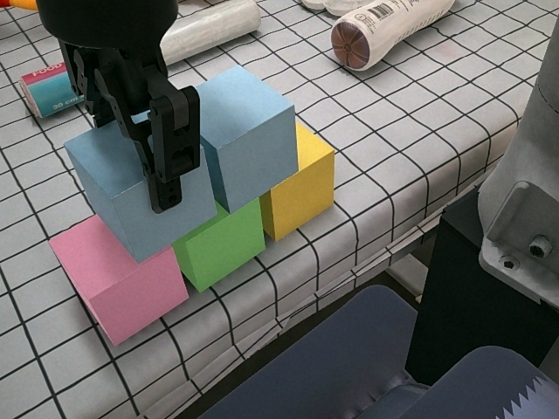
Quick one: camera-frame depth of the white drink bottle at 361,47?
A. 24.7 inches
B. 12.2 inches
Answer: A
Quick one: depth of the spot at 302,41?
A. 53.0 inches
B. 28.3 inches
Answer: B
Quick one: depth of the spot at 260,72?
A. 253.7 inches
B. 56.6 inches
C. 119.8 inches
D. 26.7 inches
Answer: D
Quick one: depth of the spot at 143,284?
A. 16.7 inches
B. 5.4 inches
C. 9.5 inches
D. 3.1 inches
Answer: A
